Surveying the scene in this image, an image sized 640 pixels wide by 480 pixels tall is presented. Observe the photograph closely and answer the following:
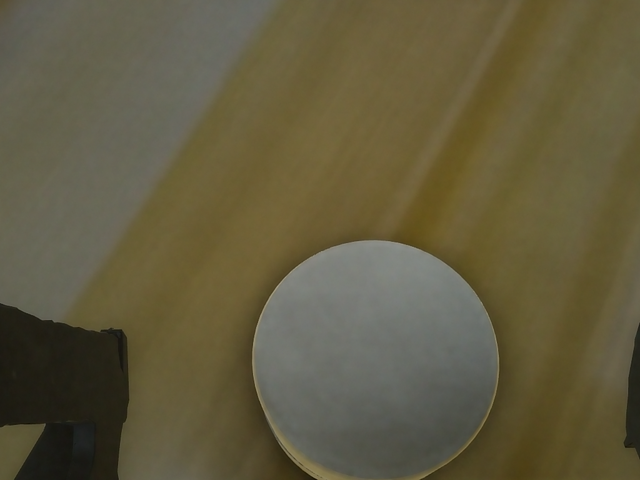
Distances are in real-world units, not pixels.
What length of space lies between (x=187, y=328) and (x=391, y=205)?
0.043 meters

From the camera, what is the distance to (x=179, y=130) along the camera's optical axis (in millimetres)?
143

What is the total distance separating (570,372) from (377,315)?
0.143 ft

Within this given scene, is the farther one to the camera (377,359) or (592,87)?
(592,87)

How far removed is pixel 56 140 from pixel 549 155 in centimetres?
9.5

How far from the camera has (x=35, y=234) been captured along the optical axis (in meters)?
0.136

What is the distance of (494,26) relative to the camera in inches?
5.99

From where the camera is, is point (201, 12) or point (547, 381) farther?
point (201, 12)

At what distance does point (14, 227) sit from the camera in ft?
0.446

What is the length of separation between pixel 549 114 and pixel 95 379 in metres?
0.104

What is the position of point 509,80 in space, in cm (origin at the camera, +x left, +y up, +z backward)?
(-3.8, 3.2, -14.7)

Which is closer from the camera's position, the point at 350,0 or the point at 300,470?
the point at 300,470

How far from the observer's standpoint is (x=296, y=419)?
0.096 m

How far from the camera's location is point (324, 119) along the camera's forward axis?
144mm

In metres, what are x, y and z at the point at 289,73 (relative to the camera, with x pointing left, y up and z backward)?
(0.006, 0.034, -0.148)

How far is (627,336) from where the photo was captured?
0.127 metres

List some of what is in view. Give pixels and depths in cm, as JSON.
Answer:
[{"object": "white gel pot", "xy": [403, 344], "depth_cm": 10.0}]

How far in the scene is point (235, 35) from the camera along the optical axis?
152 millimetres
